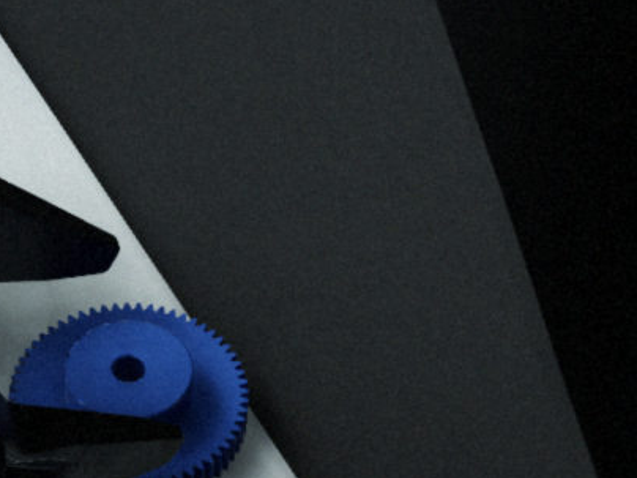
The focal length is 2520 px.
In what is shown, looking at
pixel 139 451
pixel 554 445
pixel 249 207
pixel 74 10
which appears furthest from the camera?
pixel 74 10

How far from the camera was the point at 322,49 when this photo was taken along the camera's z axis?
0.78m

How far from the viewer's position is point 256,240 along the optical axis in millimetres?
727

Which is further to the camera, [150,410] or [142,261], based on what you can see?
[142,261]

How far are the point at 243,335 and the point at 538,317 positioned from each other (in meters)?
0.08

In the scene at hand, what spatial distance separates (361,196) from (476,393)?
79 mm

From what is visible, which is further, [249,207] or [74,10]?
[74,10]

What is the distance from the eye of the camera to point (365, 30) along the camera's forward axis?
0.79 metres

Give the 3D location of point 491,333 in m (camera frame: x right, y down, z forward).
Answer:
(0.049, 0.027, 0.708)

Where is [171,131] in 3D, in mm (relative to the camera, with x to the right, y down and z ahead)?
(-44, -32, 754)

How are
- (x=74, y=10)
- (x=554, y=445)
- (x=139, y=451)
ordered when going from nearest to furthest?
(x=139, y=451)
(x=554, y=445)
(x=74, y=10)

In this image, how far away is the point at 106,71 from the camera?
30.30 inches

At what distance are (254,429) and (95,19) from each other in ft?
0.56

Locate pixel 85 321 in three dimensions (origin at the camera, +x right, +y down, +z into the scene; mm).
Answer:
(-63, 22, 682)

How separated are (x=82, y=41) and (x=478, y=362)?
0.555 ft

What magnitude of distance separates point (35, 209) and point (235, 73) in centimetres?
13.1

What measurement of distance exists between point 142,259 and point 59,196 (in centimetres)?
3.4

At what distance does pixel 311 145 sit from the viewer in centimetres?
75.4

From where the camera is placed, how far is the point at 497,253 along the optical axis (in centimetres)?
72.9

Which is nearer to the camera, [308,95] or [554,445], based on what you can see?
[554,445]

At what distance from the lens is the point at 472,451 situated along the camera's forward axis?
680mm

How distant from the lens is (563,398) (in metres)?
0.69

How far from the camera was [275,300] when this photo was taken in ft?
2.34
